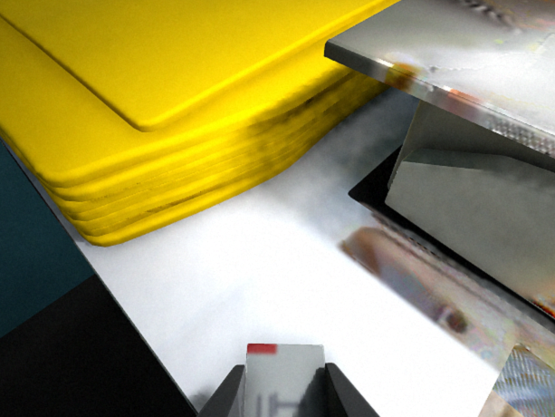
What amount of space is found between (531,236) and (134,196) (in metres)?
0.16

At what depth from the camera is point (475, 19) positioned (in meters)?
0.10

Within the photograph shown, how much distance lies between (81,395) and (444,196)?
0.92 m

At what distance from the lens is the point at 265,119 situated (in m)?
0.15

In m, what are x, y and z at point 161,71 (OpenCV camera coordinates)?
(-0.056, -0.067, 0.156)

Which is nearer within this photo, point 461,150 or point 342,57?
point 342,57

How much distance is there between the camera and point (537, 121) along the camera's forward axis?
0.07 metres

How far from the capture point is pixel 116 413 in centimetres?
72.4

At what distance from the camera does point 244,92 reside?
0.15m

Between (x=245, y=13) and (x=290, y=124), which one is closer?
(x=290, y=124)

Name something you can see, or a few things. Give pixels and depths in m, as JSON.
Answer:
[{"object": "sewing machine component", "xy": [516, 242], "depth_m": 0.120}]

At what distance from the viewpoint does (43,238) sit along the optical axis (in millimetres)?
759

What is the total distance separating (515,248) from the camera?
0.12m

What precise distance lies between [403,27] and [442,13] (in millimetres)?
18

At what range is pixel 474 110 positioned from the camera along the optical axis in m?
0.08

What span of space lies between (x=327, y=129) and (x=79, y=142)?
0.13 metres

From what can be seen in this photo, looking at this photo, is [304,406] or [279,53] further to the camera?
[279,53]

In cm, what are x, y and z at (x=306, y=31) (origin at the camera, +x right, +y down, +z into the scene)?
(1.6, -9.6, 17.3)
